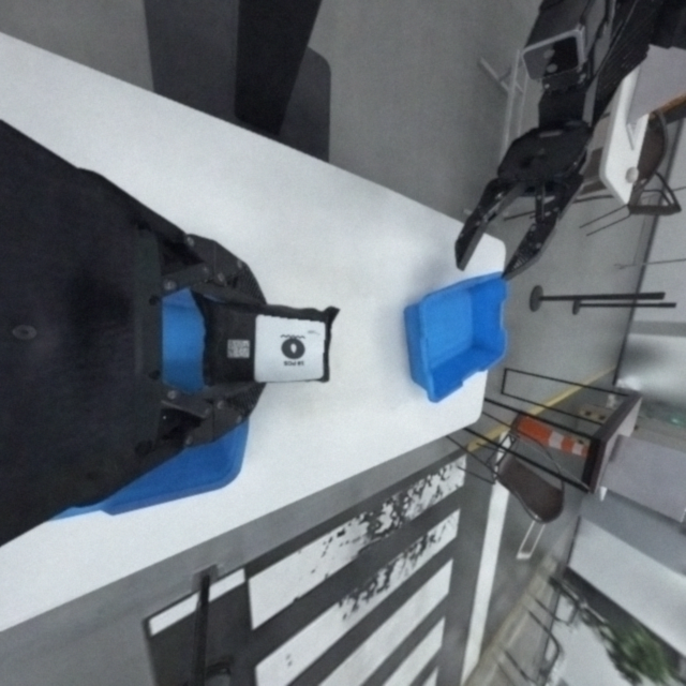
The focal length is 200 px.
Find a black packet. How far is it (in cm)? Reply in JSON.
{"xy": [280, 328], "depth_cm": 17.3}
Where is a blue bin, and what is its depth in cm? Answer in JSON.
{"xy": [453, 322], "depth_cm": 55.2}
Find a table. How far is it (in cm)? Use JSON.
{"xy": [614, 138], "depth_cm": 97.6}
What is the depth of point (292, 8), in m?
0.417
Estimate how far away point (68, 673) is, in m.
0.861
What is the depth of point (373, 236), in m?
0.388
